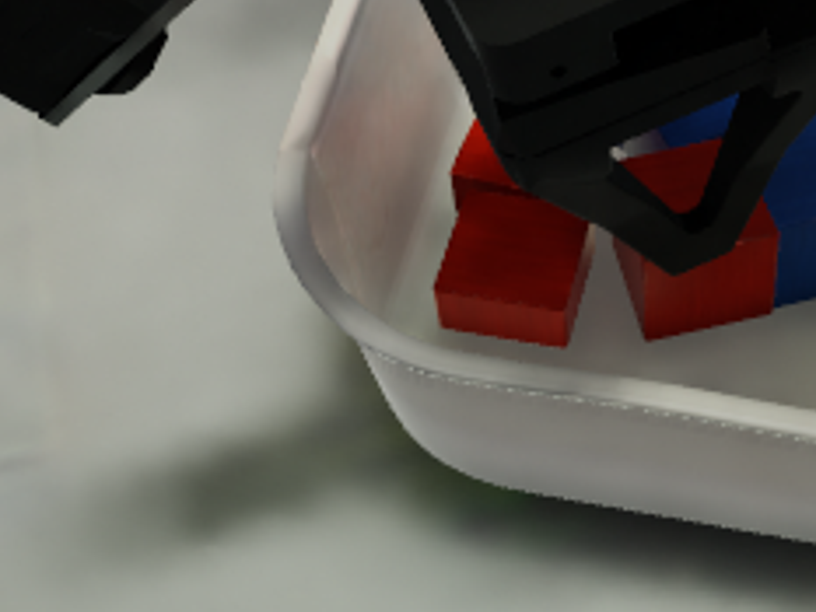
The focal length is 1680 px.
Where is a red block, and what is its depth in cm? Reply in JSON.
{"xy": [520, 253], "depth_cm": 39.2}
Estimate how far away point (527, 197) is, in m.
0.407
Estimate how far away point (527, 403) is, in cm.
33.0
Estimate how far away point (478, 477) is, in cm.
37.0
